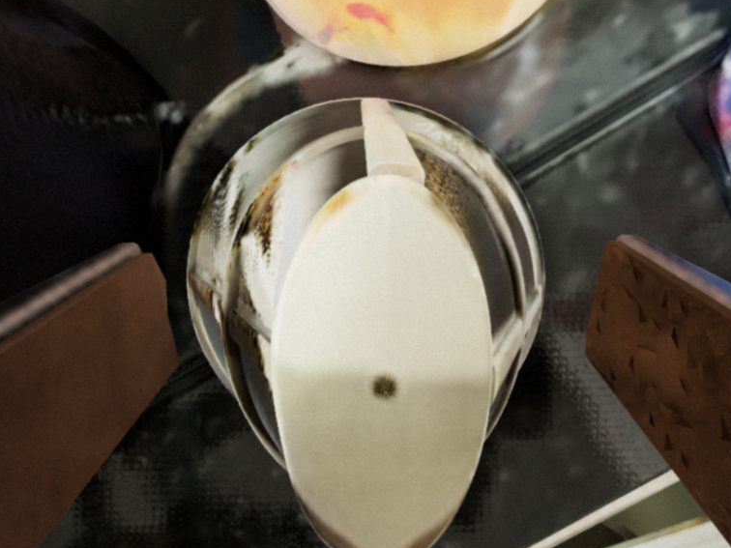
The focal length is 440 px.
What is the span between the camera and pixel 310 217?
7.8 centimetres

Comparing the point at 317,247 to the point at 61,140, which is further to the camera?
the point at 61,140

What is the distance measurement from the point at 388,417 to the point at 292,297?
0.025 metres

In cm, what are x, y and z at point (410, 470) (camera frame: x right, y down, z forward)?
(0.8, 3.4, 7.3)

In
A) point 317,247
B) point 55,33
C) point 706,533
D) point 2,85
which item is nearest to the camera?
point 317,247

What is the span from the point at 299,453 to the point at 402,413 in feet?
0.061

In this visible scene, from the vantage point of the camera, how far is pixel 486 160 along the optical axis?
0.139 metres

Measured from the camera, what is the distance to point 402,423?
72mm

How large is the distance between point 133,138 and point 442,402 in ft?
0.497

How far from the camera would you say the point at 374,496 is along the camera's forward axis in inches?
2.90

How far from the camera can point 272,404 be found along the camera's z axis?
0.087m

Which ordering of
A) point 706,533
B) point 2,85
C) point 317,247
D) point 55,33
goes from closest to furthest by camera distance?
point 317,247, point 2,85, point 55,33, point 706,533

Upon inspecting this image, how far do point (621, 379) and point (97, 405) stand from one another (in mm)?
85

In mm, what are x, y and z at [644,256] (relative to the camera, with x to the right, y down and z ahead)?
(47, -3, 70)

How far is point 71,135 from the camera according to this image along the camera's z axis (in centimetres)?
14.5

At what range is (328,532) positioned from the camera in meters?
0.075

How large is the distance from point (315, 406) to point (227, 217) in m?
0.074

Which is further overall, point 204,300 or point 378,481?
point 204,300

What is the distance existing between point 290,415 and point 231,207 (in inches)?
2.93

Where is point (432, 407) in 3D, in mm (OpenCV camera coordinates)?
(11, 22, 71)

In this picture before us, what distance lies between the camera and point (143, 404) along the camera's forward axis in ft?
0.259

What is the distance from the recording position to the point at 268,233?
9.5 centimetres

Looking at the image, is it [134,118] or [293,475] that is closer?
[293,475]
